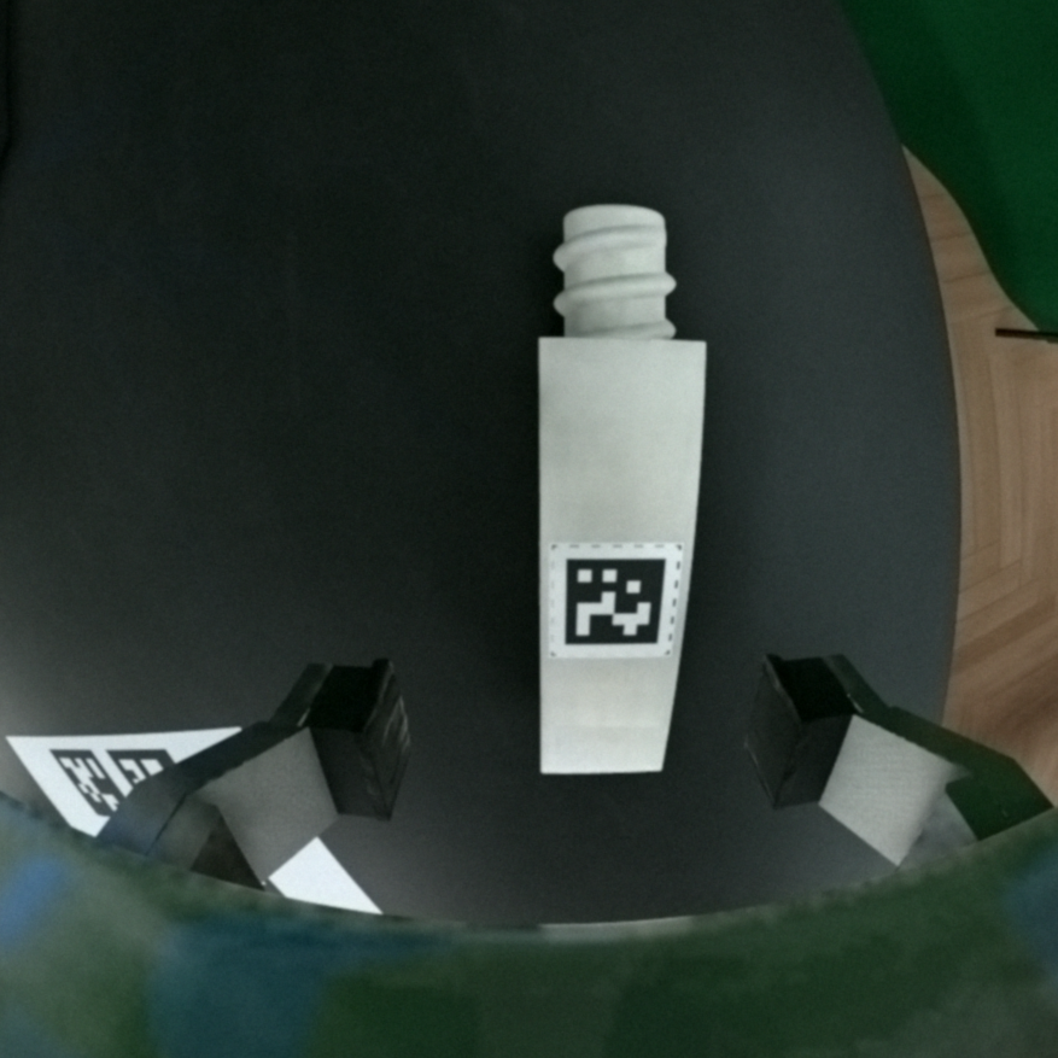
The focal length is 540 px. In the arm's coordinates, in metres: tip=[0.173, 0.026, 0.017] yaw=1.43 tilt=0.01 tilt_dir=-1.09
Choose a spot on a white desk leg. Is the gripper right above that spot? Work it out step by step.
White desk leg: pixel (609, 668)
Spot straight below the gripper: (576, 617)
Offset right in the image ≈ 0.007 m
Offset up in the image ≈ -0.012 m
Image right, in the arm's axes = (cos(yaw), sin(yaw)) = (cos(1.43), sin(1.43)) = (0.140, 0.990)
Image up, in the arm's axes = (-sin(yaw), cos(yaw)) = (-0.990, 0.140)
Move = offset right × image right + offset up × image up = 0.007 × (0.140, 0.990) + (-0.012) × (-0.990, 0.140) = (0.013, 0.005) m
New position = tip + move = (0.173, 0.026) + (0.013, 0.005) = (0.186, 0.031) m
Length of the move = √(0.013² + 0.005²) = 0.014 m
Lined up (within 0.02 m)? 0.014 < 0.02, so yes
